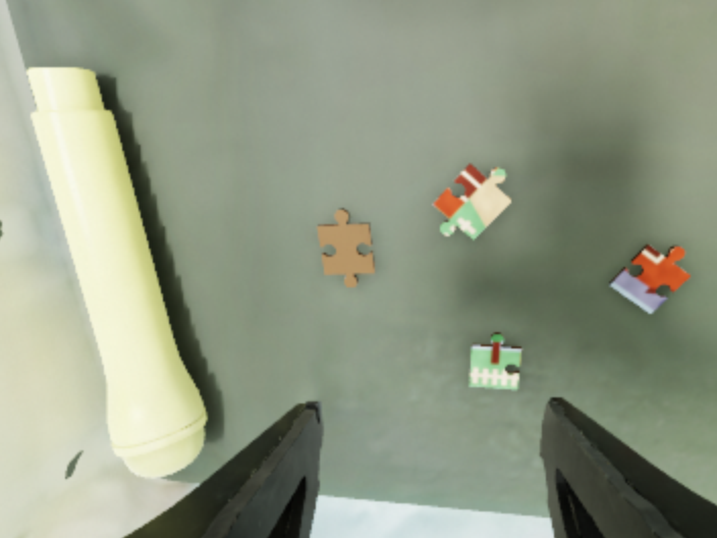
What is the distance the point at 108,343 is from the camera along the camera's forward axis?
0.857 feet

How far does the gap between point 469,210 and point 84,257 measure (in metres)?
0.203

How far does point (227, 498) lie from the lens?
63 millimetres

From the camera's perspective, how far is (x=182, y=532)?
2.25 inches

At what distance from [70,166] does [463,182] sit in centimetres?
19.5

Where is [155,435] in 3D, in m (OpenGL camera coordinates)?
(-0.110, -0.093, -0.279)

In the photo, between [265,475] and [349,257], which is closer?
[265,475]

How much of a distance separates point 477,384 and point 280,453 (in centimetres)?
20.6

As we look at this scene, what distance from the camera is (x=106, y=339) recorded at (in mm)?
260

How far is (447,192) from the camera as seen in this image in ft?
0.681

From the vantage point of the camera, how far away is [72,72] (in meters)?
0.217

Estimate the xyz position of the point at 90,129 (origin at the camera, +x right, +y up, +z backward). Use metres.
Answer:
(-0.127, 0.072, -0.224)

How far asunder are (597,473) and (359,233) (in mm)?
183

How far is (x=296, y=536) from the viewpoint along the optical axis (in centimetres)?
8.3

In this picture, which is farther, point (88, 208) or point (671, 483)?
point (88, 208)

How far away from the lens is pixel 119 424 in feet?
0.903

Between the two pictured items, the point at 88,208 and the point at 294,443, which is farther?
the point at 88,208
